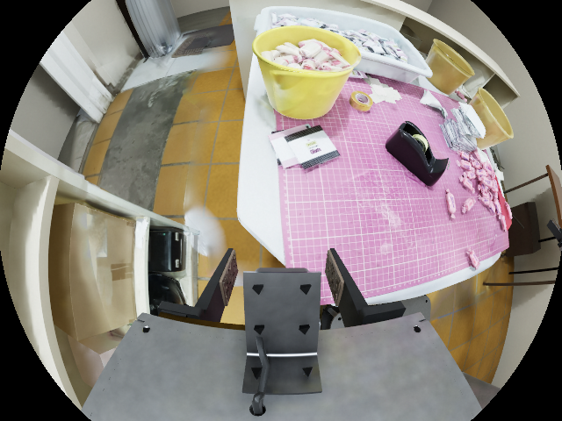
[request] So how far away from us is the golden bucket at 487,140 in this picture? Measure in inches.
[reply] Around 10.8 in
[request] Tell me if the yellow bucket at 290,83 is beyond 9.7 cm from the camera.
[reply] Yes
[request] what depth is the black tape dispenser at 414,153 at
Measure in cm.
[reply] Around 25.1 cm
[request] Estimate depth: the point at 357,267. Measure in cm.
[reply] Around 24.9 cm
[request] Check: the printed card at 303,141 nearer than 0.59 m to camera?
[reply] Yes
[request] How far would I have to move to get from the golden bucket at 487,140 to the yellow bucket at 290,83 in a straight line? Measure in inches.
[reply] Around 20.5 in
